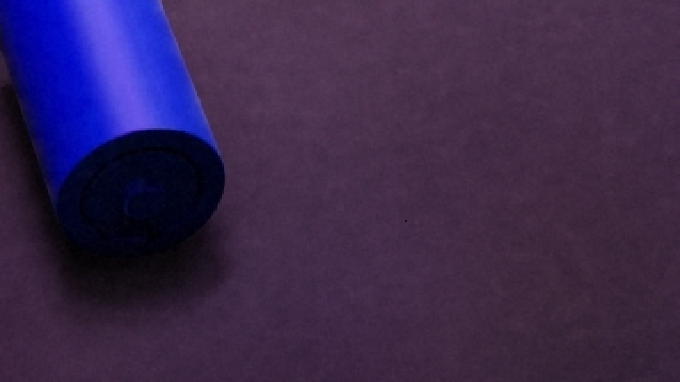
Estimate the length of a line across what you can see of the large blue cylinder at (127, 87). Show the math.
True size ≈ 3.2 cm
Endpoints: (26, 127), (185, 65)
Apparent size = √((185 - 26)² + (127 - 65)²) = 171 px
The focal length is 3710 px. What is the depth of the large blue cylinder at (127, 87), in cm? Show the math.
Distance from the camera = focal length · true size / apparent size = 3710 · 3.2 / 171 = 69.4 cm
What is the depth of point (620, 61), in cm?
74.6
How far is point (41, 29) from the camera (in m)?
0.712
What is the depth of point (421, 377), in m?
0.682
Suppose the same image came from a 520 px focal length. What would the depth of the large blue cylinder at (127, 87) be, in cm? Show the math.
Distance from the camera = focal length · true size / apparent size = 520 · 3.2 / 171 = 9.7 cm
